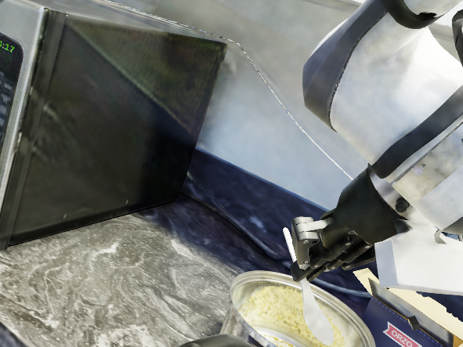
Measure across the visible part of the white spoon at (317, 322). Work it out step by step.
Actual size ≈ 6.4 cm
Edges: (301, 291), (329, 345)
Size in the image = √((329 - 301)² + (345 - 291)²) = 61 px
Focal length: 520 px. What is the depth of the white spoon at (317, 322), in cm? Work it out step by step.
Distance from the camera = focal length · actual size / size in the image = 520 · 6.4 / 61 = 54.6 cm
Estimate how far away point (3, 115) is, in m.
0.672
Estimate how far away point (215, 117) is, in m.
1.125
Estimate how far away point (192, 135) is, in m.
1.027
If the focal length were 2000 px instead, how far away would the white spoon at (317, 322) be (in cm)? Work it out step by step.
Distance from the camera = focal length · actual size / size in the image = 2000 · 6.4 / 61 = 209.8 cm
